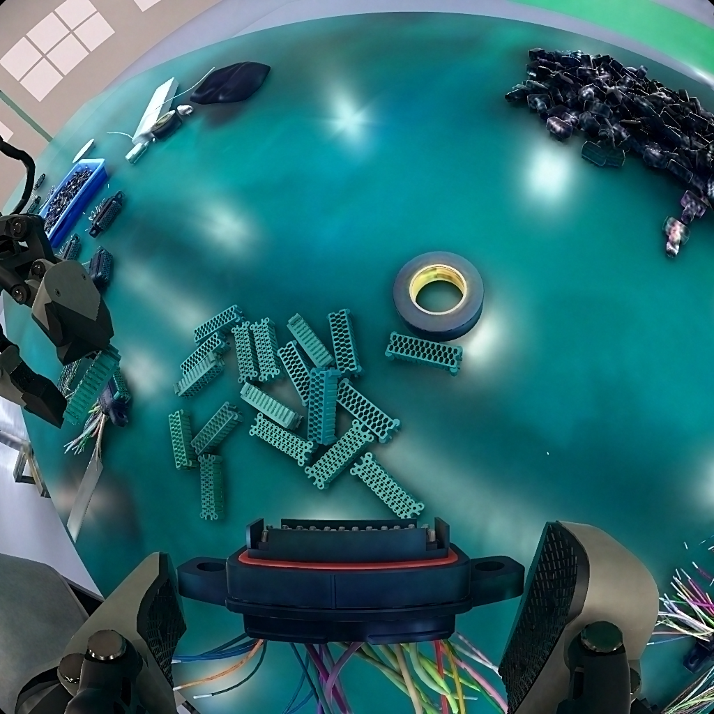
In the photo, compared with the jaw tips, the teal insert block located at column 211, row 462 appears higher.
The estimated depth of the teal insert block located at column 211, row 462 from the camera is 24.3 cm.
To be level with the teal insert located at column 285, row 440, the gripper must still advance 14.1 cm.
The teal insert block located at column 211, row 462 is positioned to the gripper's left.
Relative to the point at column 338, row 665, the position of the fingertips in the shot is higher.
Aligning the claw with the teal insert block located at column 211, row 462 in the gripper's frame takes 11.1 cm to the left and 3.3 cm down.
